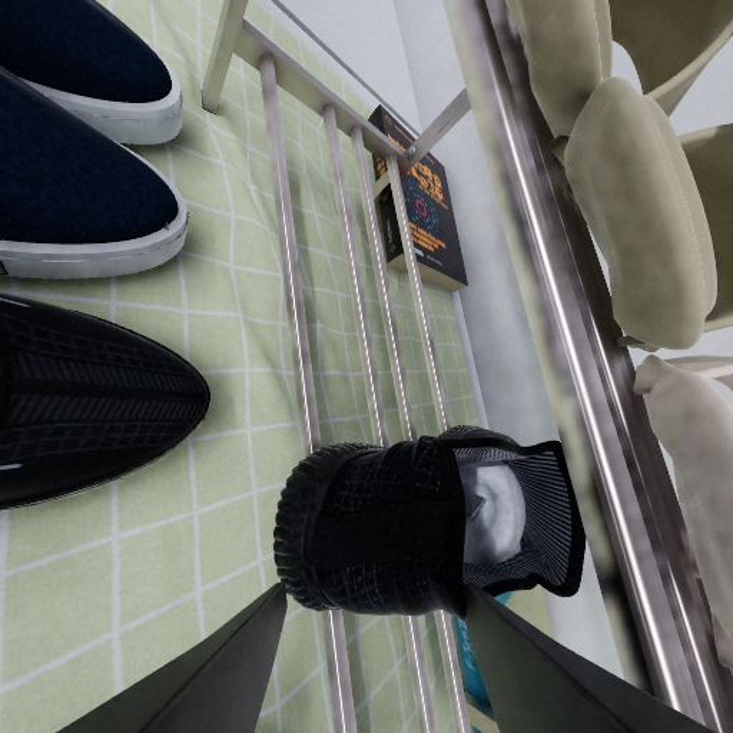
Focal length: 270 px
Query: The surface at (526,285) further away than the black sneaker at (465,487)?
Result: No
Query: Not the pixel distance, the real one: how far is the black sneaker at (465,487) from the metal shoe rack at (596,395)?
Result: Approx. 12.9 cm
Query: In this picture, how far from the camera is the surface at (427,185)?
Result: Approx. 45.3 cm
